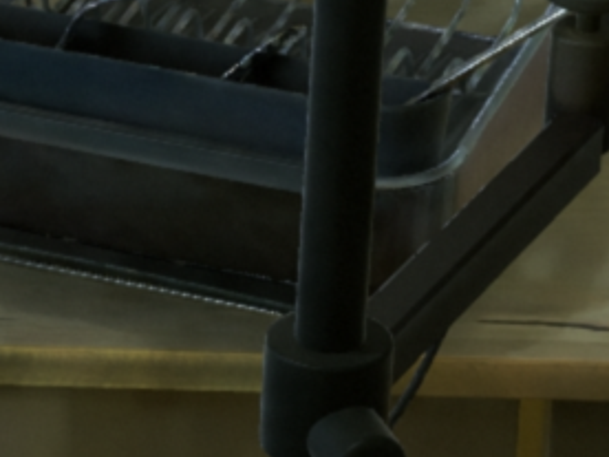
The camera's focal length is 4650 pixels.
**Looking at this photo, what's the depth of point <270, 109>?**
approx. 2.31 metres

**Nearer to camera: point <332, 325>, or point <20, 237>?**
point <332, 325>

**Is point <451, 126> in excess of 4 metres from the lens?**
no

